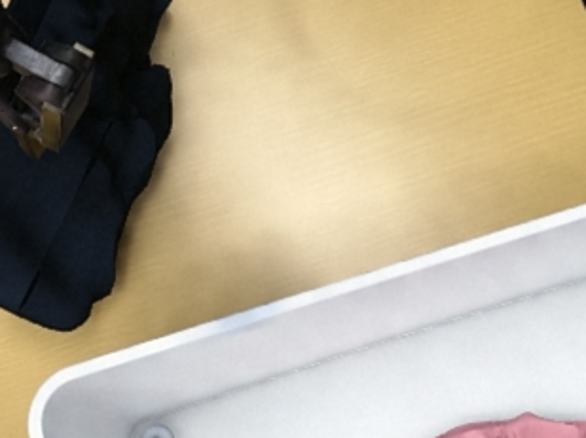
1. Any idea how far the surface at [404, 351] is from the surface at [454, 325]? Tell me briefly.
Best guess: 1.4 inches.
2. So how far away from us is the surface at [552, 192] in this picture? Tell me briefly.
Roughly 25.7 inches from the viewpoint.
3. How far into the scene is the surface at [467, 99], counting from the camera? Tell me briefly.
Roughly 26.6 inches from the viewpoint.
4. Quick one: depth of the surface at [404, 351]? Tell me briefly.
24.7 inches.
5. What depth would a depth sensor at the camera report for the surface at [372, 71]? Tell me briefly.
I'd estimate 26.9 inches.
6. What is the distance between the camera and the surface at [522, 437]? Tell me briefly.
Depth: 23.2 inches.
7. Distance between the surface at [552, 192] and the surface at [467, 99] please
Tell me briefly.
About 3.3 inches.
